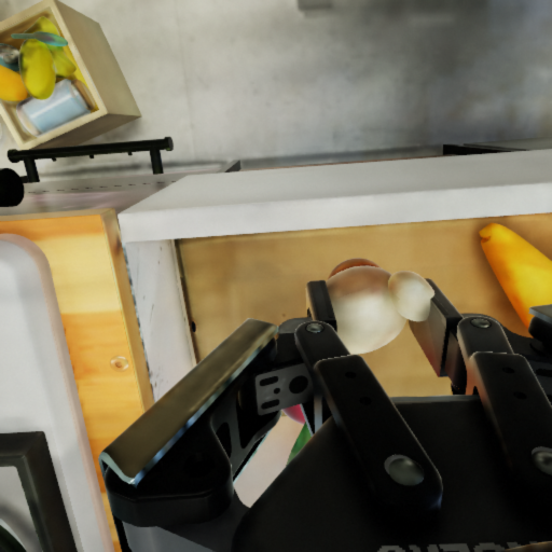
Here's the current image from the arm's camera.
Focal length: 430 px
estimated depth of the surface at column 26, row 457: 16 centimeters
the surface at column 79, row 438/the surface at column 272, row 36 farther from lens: the surface at column 272, row 36
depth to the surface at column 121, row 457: 8 centimeters
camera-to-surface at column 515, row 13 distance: 61 centimeters
